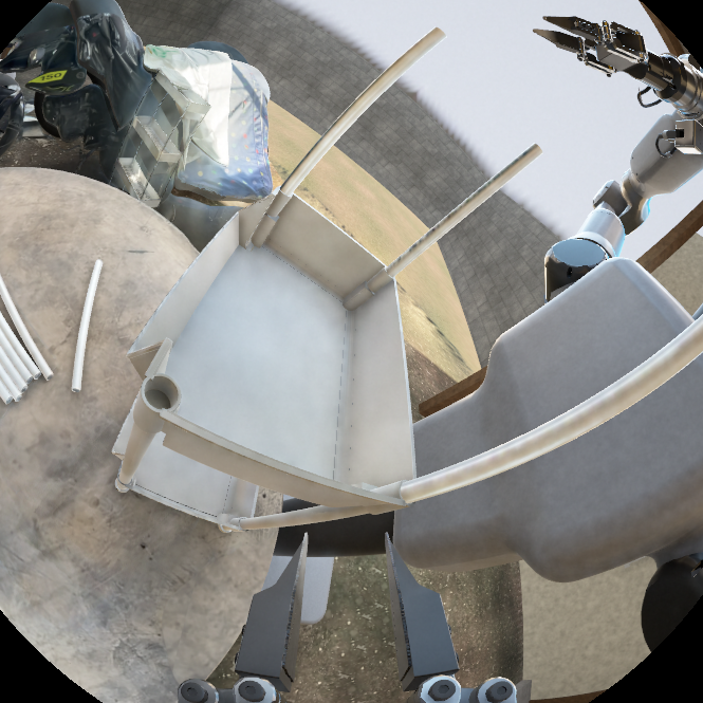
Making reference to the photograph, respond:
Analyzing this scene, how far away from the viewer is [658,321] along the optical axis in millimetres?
161

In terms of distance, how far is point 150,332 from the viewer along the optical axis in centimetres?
15.7

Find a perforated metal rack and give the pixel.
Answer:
(195, 100)

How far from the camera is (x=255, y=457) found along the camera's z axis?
125mm

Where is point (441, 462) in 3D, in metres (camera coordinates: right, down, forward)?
(0.098, 0.122, 0.310)

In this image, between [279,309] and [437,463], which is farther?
[437,463]

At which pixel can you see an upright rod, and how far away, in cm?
[145, 440], 13.5 cm

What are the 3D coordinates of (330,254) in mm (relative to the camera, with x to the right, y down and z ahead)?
(-24, -112, 340)

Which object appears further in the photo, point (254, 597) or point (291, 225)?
point (291, 225)

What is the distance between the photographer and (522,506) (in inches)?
7.83

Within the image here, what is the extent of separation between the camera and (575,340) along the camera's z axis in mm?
230

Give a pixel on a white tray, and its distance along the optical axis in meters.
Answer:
(241, 395), 0.213 meters

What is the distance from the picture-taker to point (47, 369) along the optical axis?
262 millimetres

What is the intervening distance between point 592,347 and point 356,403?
22.3 centimetres

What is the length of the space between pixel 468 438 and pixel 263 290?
0.855 ft

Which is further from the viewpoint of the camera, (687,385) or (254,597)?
(687,385)

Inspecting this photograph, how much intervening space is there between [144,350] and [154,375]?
3.0 cm

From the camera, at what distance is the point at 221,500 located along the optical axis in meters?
0.374

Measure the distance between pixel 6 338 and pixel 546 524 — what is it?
63.3 centimetres

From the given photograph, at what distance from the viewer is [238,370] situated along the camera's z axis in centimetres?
22.2
